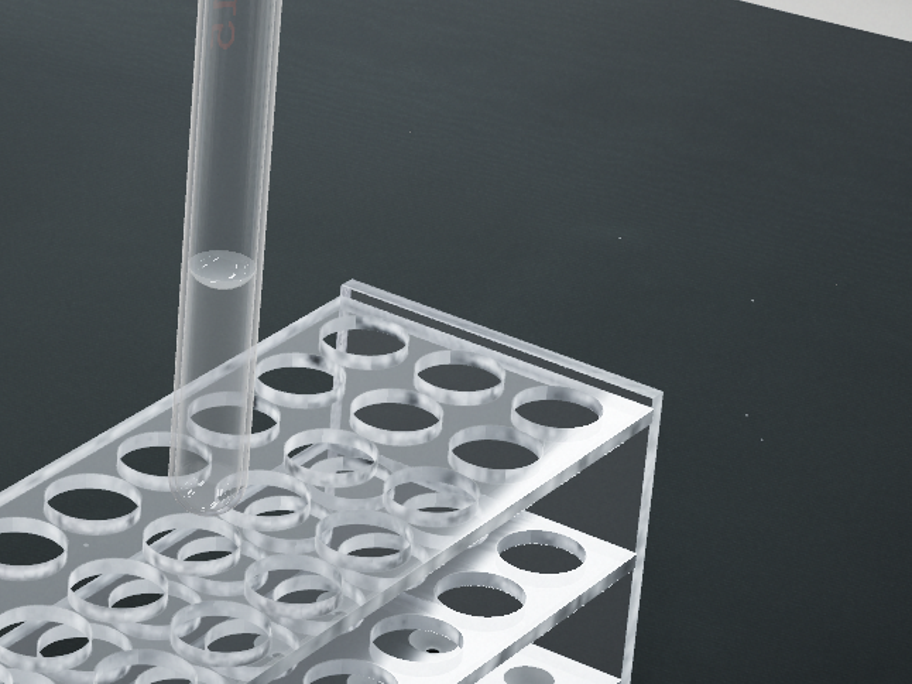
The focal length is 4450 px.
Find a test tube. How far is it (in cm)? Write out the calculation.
Location: (195, 481)
Edge pixels: (189, 143), (271, 149)
Apparent size = √((271 − 189)² + (149 − 143)²) = 82 px
True size ≈ 1.5 cm
Distance from the camera = focal length × true size ÷ apparent size = 4450 × 1.5 ÷ 82 = 81.4 cm
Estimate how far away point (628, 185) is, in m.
1.217
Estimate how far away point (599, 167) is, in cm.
122.7
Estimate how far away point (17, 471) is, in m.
1.051
